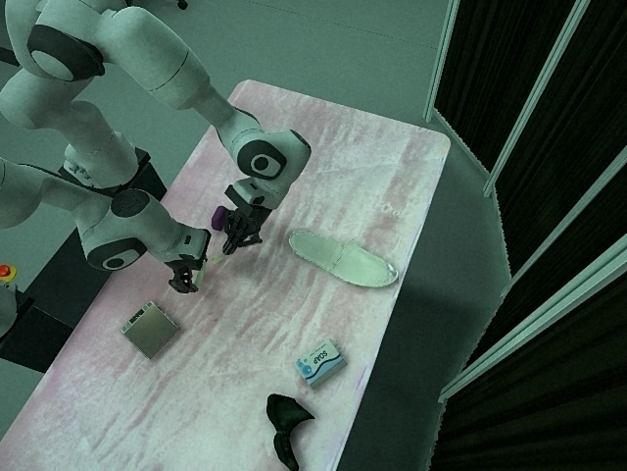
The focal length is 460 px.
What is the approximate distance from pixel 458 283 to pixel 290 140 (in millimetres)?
1202

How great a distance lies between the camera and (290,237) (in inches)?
47.82

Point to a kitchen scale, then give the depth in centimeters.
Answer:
(149, 325), 112.3 centimeters

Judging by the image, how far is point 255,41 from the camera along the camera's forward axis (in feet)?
8.812

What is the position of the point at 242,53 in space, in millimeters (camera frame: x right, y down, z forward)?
(-407, -1041, 2646)

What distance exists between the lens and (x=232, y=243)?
1.145m

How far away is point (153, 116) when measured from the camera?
8.066 ft

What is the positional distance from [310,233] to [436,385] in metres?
0.914

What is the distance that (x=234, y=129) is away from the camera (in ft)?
3.342

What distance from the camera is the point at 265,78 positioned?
2547 mm

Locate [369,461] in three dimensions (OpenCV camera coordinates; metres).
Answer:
(0.201, 0.804, 1.645)

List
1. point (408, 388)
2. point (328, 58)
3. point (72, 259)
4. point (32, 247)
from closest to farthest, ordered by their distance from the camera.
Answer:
point (408, 388) → point (72, 259) → point (32, 247) → point (328, 58)

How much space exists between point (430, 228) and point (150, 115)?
157.1 centimetres

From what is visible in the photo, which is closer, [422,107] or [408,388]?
[408,388]

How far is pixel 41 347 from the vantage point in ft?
4.157

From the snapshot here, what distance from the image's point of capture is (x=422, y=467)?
162.8 cm

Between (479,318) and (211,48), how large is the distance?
2.065 metres

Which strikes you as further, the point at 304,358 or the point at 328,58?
the point at 328,58

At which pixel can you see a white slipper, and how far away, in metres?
(370, 267), 1.162 metres
